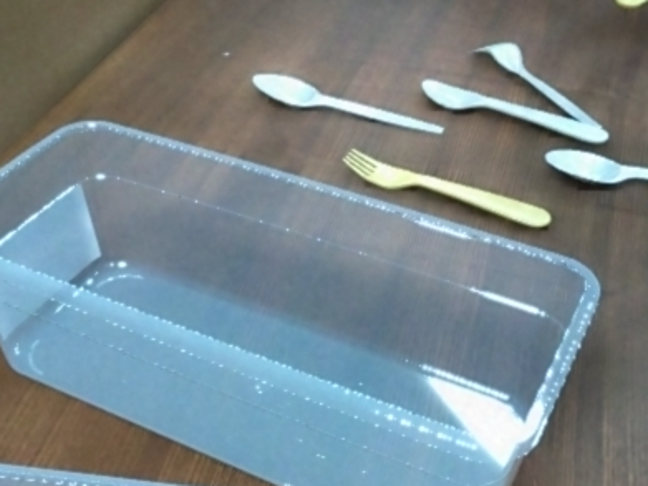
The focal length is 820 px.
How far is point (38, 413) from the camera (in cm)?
45.6
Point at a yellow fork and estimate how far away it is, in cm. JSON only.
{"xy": [512, 213], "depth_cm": 57.4}
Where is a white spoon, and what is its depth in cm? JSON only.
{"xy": [602, 171], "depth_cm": 61.9}
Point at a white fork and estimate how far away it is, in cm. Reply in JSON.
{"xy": [511, 62], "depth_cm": 73.2}
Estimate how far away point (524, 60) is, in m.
0.76
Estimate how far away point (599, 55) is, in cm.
76.3
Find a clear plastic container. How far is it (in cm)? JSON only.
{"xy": [140, 239], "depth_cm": 52.7}
